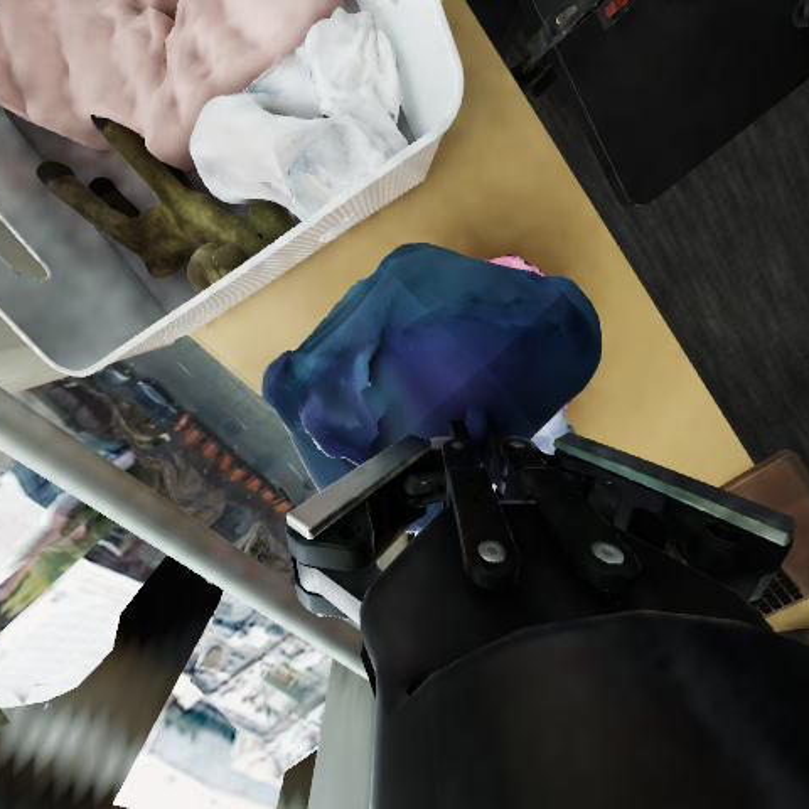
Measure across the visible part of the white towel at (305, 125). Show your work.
Physical size ~ 20.0 cm
Endpoints: (212, 193), (397, 59)
Size in pixels = sqrt((397 - 212)**2 + (193 - 59)**2) = 228 px
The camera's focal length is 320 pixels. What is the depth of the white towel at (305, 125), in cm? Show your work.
Distance = focal length * physical size / size in pixels = 320 * 20.0 / 228 = 28.1 cm
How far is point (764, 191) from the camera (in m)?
0.986
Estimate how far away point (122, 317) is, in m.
0.346
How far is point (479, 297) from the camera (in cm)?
14.7
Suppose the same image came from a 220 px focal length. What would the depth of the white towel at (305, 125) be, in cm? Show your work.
Distance = focal length * physical size / size in pixels = 220 * 20.0 / 228 = 19.3 cm
